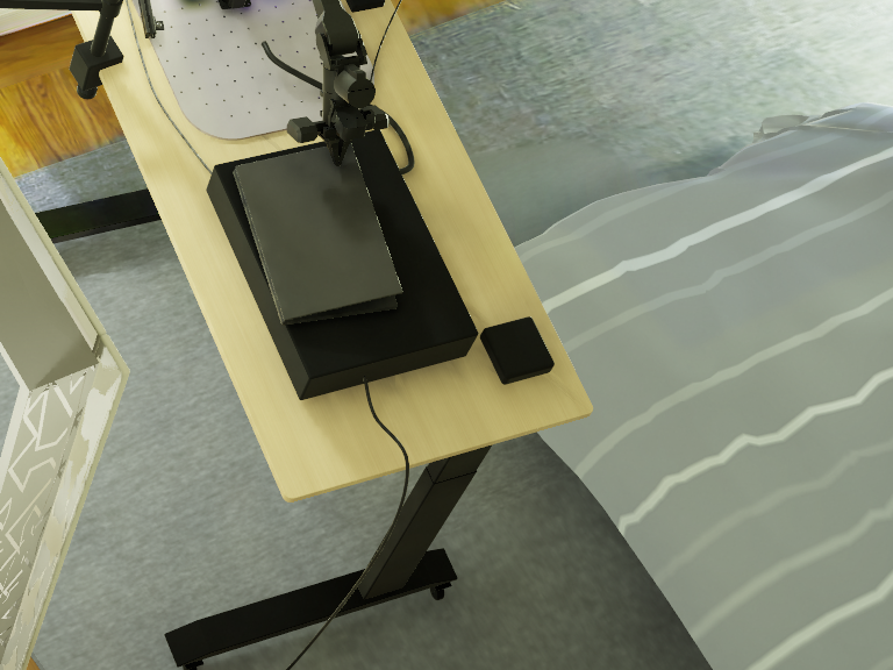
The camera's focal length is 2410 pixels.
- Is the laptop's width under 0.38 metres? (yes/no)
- yes
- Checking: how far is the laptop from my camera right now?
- ~4.53 metres
